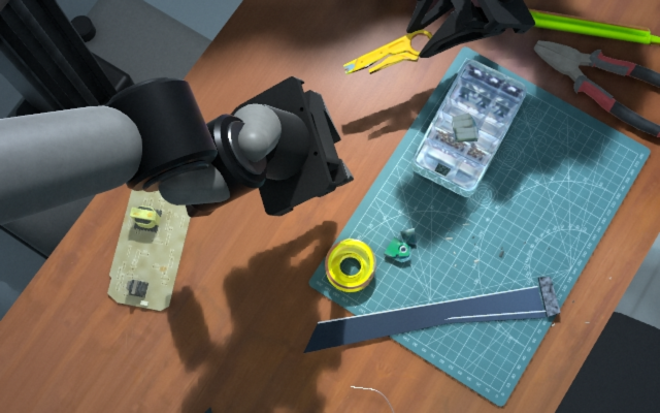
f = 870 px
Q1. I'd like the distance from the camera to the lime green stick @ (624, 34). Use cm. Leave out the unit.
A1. 91.3

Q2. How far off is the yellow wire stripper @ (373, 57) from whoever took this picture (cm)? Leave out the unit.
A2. 84.6

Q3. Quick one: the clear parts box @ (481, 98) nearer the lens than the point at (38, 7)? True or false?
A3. true

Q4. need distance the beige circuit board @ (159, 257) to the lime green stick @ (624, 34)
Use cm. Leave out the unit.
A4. 53.3

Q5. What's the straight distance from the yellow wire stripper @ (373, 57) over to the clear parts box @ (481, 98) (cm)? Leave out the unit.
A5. 12.9

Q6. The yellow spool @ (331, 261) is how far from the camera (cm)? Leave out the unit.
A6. 85.2

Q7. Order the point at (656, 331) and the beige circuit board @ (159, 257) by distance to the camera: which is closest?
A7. beige circuit board @ (159, 257)

